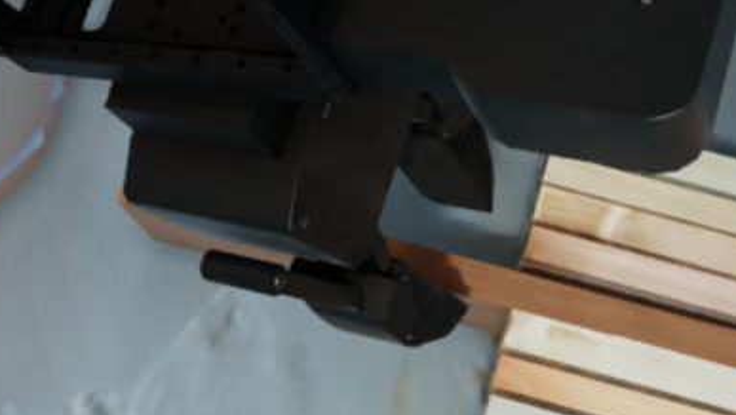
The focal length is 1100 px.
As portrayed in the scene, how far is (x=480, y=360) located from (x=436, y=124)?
156 mm

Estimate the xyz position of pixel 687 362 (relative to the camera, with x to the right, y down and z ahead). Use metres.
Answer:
(0.119, 0.058, 0.409)

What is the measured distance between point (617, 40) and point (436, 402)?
0.298 metres

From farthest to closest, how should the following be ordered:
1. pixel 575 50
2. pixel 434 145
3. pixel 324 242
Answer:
pixel 434 145
pixel 324 242
pixel 575 50

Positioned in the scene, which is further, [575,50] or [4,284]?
[4,284]

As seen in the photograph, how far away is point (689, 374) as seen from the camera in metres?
0.408

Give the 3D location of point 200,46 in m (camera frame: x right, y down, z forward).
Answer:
(-0.040, -0.038, 0.260)

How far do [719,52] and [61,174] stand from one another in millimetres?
370

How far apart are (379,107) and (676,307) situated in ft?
0.627

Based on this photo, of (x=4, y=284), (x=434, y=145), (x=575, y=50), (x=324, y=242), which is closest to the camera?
(x=575, y=50)

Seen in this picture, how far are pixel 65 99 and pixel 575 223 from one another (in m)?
0.248

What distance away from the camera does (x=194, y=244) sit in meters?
0.479

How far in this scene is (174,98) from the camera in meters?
0.262

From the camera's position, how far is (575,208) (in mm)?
428

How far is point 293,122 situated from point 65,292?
0.855 feet

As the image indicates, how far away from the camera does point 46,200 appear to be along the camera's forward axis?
0.506 metres

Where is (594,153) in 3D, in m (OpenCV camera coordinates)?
(0.044, -0.011, 0.212)

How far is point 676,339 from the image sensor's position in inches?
16.20

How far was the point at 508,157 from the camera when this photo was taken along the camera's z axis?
50.0 centimetres

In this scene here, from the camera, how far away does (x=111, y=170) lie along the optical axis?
508 mm

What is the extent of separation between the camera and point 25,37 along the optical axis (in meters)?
0.272

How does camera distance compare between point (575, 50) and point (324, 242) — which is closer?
point (575, 50)
